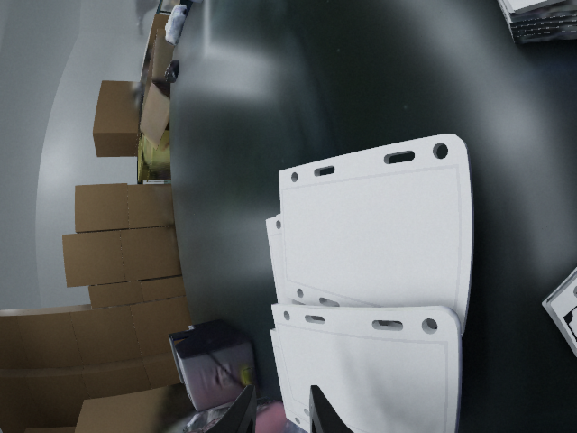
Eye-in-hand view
(1) Which one is deeper in the image, the spot at (487, 68) or the white flat plate seen at (562, 298)?
Solution: Between the white flat plate seen at (562, 298) and the spot at (487, 68), the more distant from the lens is the spot at (487, 68).
(2) Is the spot at (369, 78) in excess of 160 millimetres from the lens?
Solution: Yes.
(3) Compare the spot at (306, 397) with the spot at (352, 324): which one is closer to the camera?
Solution: When the spot at (306, 397) and the spot at (352, 324) are compared by distance to the camera, the closer is the spot at (352, 324).
(4) Is the spot at (196, 404) located more distant from the camera compared to the spot at (478, 304)?
Solution: Yes.
(5) Checking: how far is the spot at (220, 33) from my camera right now?
Solution: From the lens, the spot at (220, 33) is about 512 millimetres away.
